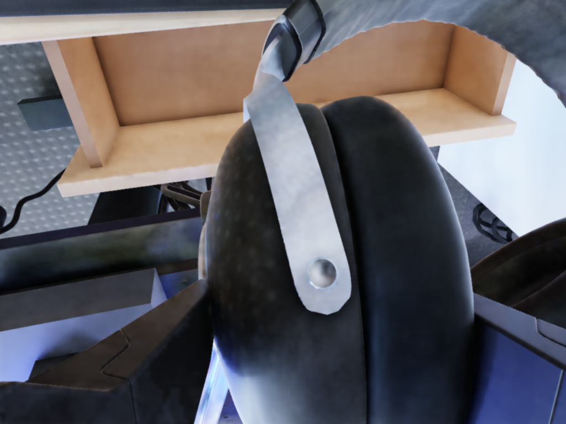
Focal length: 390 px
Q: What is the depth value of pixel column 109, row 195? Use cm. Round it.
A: roughly 52 cm
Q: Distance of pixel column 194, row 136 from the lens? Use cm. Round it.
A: roughly 37 cm
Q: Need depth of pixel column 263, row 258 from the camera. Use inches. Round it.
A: roughly 3 in
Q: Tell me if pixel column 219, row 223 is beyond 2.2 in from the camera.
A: yes
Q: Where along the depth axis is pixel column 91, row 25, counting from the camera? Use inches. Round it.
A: roughly 8 in
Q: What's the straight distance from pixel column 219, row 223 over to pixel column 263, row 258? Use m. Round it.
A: roughly 0.02 m
